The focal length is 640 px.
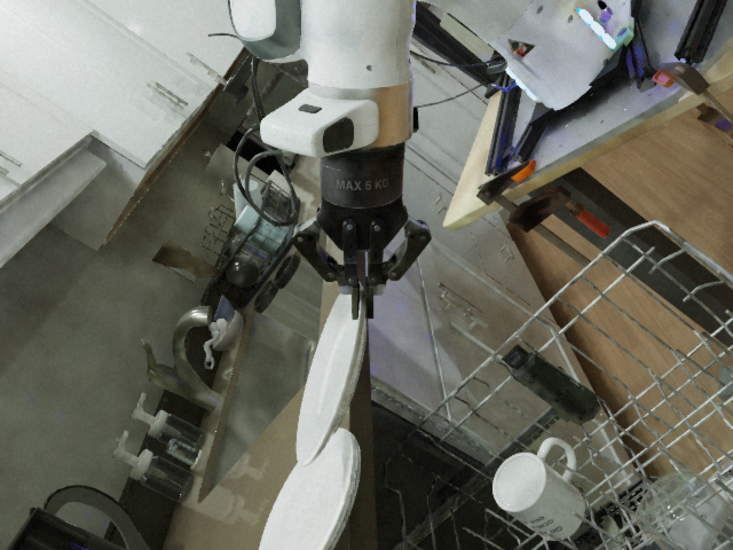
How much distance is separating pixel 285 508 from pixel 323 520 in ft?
0.40

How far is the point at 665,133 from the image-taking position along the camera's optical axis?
224.7 cm

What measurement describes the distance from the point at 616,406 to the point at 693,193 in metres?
0.72

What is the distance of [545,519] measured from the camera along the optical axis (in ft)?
2.69

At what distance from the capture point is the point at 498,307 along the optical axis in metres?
1.71

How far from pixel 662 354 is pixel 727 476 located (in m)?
1.02

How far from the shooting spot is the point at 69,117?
5.309 feet

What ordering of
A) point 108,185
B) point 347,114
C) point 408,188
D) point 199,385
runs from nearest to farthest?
point 347,114 < point 199,385 < point 108,185 < point 408,188

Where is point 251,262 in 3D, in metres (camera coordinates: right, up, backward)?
(-0.329, 0.034, -1.833)

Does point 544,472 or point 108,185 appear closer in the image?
point 544,472

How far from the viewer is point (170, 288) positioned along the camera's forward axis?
76.09 inches

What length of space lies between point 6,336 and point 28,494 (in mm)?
396

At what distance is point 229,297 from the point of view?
6.197 ft

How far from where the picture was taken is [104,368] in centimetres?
152.6

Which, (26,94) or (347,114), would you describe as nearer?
(347,114)

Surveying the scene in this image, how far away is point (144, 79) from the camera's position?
7.083 feet

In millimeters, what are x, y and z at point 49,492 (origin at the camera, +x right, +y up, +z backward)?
(-595, -408, -1207)
